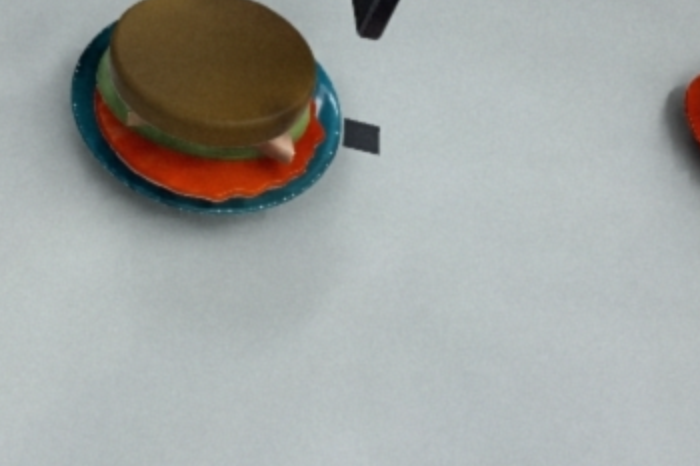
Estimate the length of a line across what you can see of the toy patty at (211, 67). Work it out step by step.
Real size ≈ 6.7 cm
Edge pixels: (108, 51), (315, 85)
Apparent size = √((315 − 108)² + (85 − 51)²) = 210 px
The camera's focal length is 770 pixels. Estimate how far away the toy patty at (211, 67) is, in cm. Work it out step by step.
Depth = focal length × real size ÷ apparent size = 770 × 6.7 ÷ 210 = 24.6 cm
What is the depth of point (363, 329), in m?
0.25
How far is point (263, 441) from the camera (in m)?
0.22
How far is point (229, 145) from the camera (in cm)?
23.3
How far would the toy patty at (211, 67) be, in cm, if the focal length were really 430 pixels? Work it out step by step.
Depth = focal length × real size ÷ apparent size = 430 × 6.7 ÷ 210 = 13.7 cm
